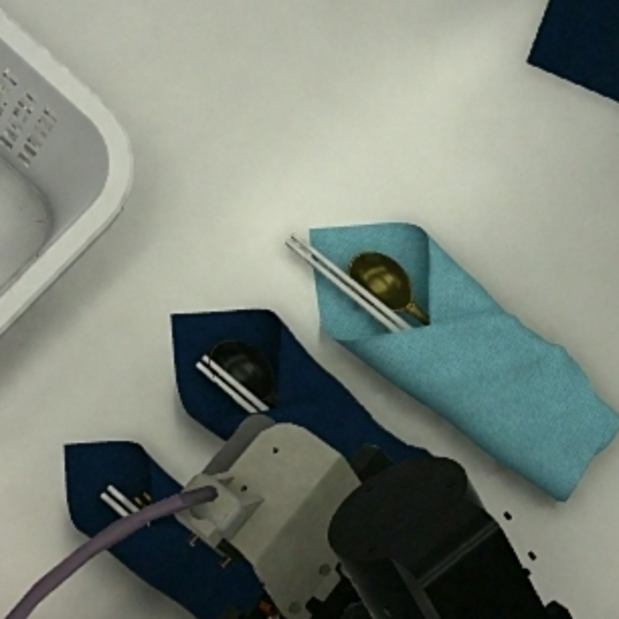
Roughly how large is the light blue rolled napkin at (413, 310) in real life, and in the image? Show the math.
Physical size ≈ 19.7 cm
Endpoints: (309, 232), (600, 452)
Apparent size = sqrt((600 - 309)^2 + (452 - 232)^2) = 365 px
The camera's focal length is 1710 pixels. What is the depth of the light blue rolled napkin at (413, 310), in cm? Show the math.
Distance = focal length * physical size / apparent size = 1710 * 19.7 / 365 = 92.3 cm
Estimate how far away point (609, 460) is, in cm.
93.7
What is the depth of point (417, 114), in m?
0.97
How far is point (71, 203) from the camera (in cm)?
87.5
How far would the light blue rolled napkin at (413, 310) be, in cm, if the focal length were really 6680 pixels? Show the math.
Distance = focal length * physical size / apparent size = 6680 * 19.7 / 365 = 360.5 cm
